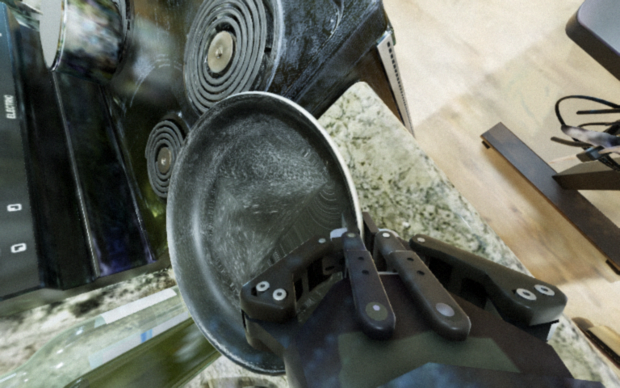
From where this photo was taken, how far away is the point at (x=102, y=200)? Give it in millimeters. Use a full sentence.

The z-distance from the camera to the point at (x=102, y=200) is 426 millimeters.

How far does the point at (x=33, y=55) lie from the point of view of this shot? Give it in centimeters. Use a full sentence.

Looking through the camera, the point at (x=33, y=55) is about 51.6 centimeters away.

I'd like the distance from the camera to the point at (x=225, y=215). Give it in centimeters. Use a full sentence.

The point at (x=225, y=215) is at a depth of 27.1 centimeters.

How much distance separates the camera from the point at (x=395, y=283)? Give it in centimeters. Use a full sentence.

From the viewpoint of this photo, the point at (x=395, y=283) is 8.7 centimeters away.

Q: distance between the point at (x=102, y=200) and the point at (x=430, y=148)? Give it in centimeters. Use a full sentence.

A straight line from the point at (x=102, y=200) to the point at (x=430, y=148) would be 122.6 centimeters long.

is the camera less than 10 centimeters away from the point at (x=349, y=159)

No.

